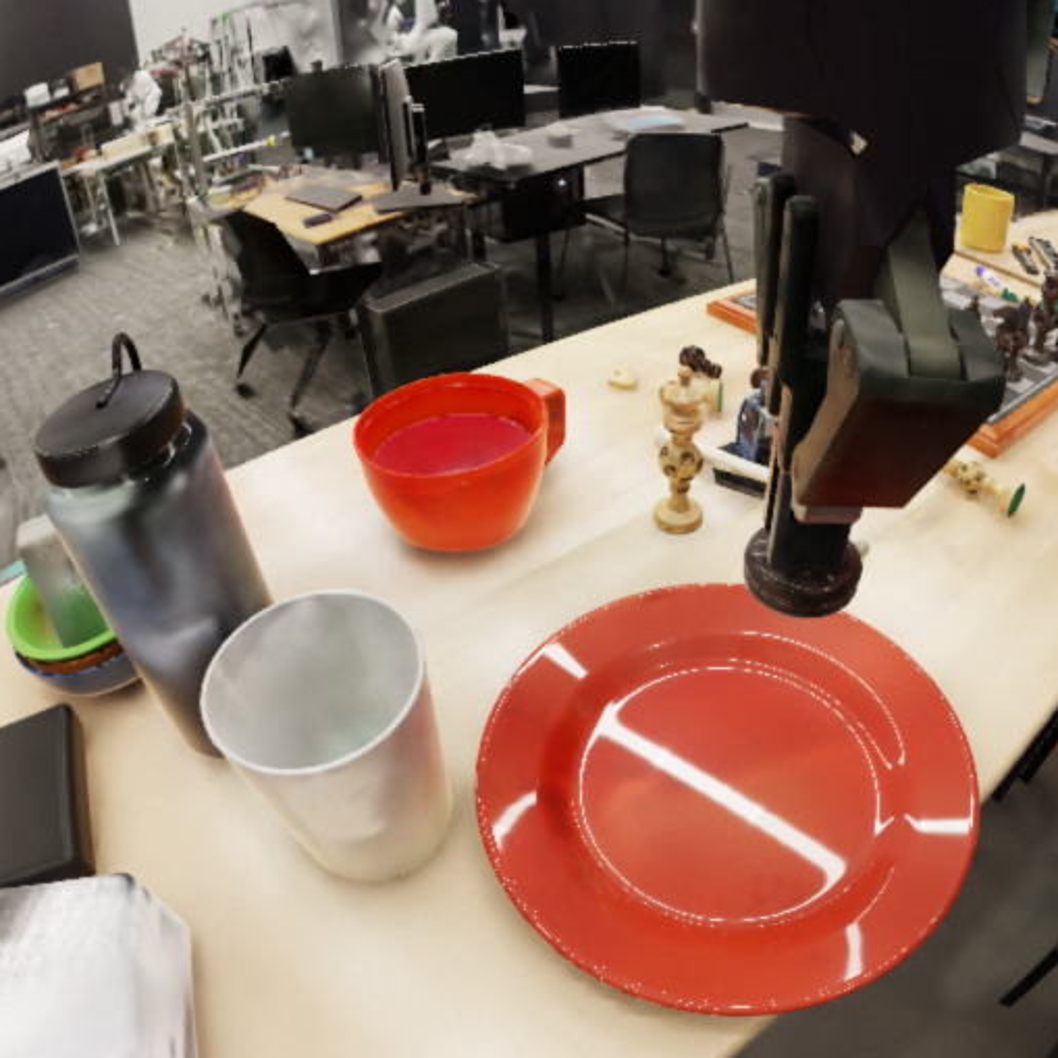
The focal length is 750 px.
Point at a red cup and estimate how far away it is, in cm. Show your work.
Position in the image: (420, 506)
Edge pixels: (360, 461), (548, 461)
Apparent span = 548 − 360 = 188 px
Real span ≈ 12.9 cm
Distance = focal length × real span / apparent span = 750 × 12.9 / 188 = 51.5 cm
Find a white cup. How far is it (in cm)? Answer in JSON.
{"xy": [296, 697], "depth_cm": 34.9}
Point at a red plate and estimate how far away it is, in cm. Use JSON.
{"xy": [676, 799], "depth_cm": 36.5}
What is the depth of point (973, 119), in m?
0.109
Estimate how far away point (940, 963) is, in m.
1.121
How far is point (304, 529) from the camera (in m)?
0.548
